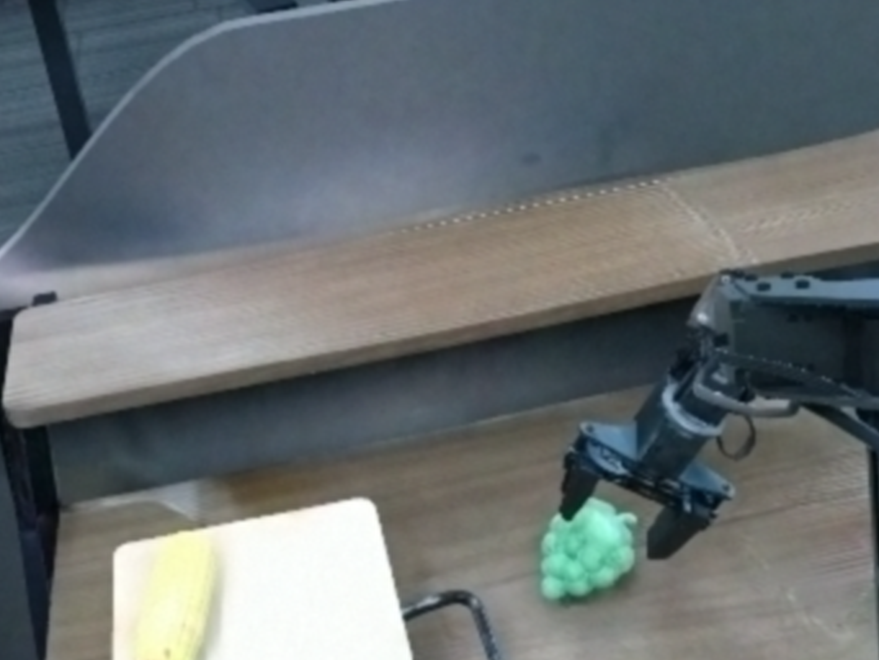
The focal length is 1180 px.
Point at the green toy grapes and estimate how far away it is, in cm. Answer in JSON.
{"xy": [581, 547], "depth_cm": 73.5}
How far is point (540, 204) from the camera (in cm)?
92.9
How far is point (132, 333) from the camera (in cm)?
84.4
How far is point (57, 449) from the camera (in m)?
1.125
